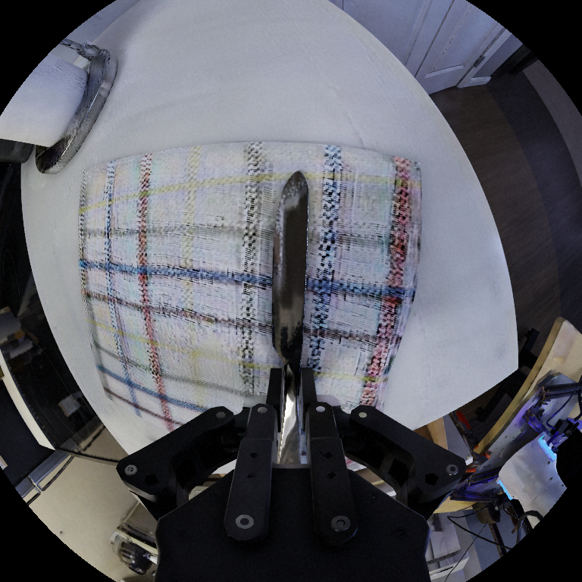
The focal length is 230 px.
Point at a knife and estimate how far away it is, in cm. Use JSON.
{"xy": [289, 216], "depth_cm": 12.5}
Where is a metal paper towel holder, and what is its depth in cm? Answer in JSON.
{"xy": [75, 137], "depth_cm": 12.5}
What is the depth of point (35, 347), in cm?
23.6
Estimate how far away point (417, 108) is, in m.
0.10
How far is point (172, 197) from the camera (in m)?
0.14
